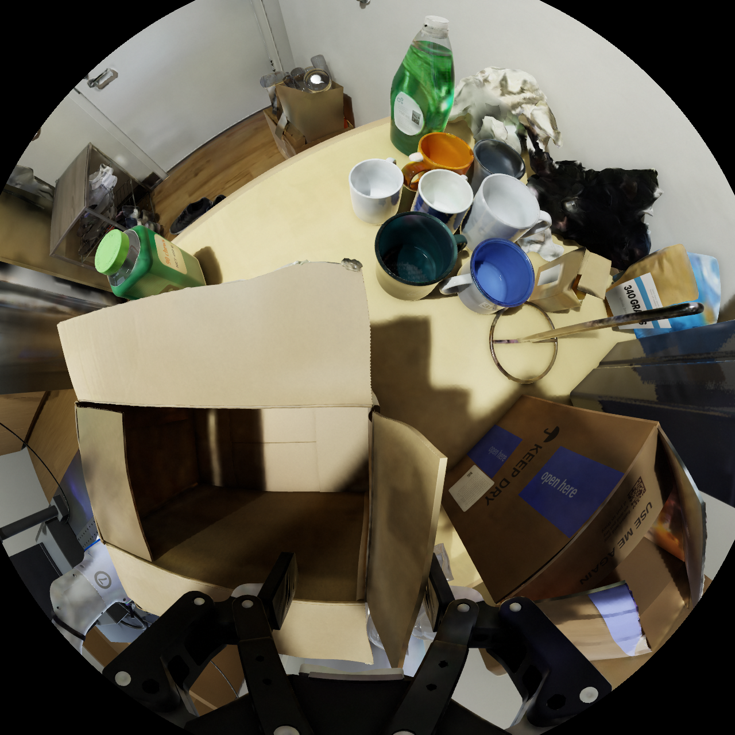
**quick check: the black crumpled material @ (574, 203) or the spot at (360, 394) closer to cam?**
spot at (360, 394)

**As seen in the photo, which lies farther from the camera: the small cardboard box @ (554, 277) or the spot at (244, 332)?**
small cardboard box @ (554, 277)

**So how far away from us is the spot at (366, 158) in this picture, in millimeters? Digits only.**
410

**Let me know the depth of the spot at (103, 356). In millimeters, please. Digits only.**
158

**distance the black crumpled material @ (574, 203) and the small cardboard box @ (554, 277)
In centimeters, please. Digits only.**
18.6

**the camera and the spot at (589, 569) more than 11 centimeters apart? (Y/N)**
Y.

